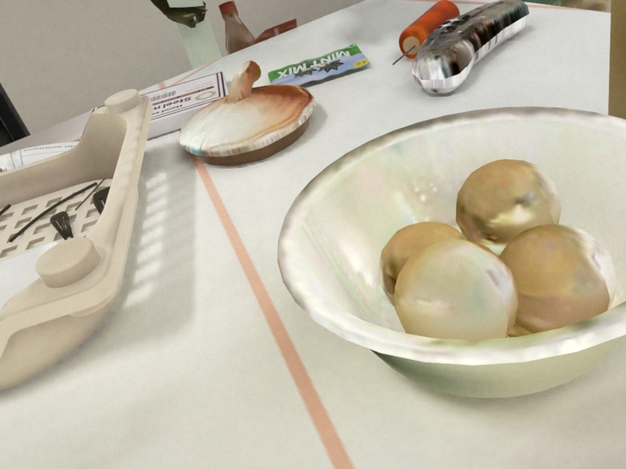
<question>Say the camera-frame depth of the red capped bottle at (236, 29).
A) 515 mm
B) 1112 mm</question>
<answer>B) 1112 mm</answer>
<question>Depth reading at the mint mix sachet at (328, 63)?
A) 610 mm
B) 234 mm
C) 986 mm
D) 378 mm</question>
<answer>D) 378 mm</answer>
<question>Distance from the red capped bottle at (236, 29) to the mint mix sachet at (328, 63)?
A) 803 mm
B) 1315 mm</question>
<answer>A) 803 mm</answer>
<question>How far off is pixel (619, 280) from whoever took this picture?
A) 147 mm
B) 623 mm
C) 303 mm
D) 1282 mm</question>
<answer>A) 147 mm</answer>
